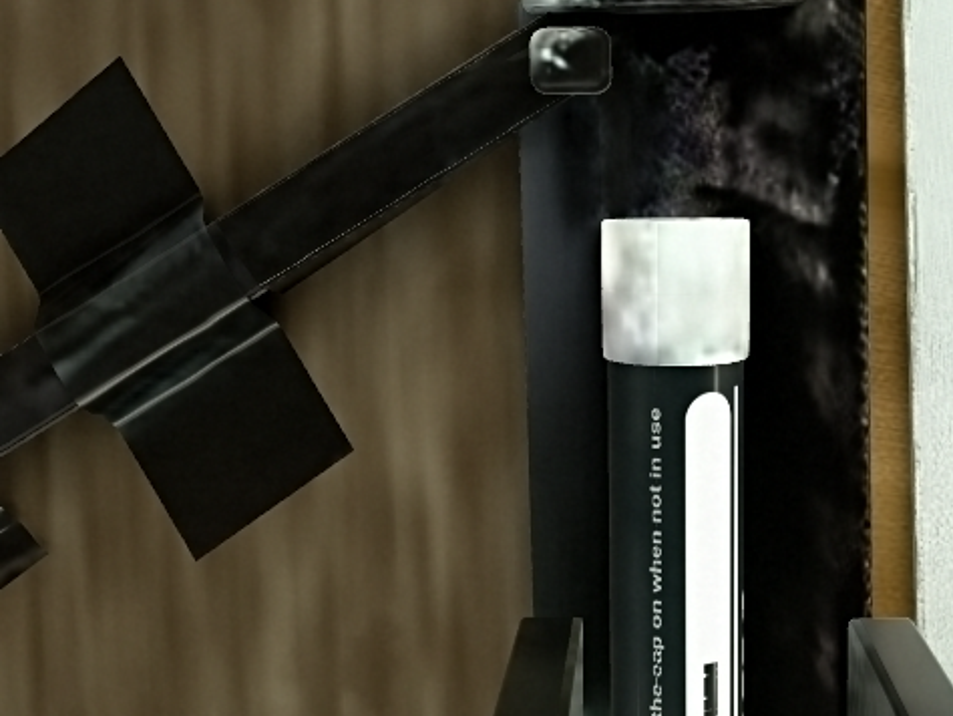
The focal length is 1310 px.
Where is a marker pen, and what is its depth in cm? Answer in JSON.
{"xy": [656, 399], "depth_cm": 15.4}
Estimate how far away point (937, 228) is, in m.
0.37
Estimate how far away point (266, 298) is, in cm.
17.2
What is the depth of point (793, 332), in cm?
16.6
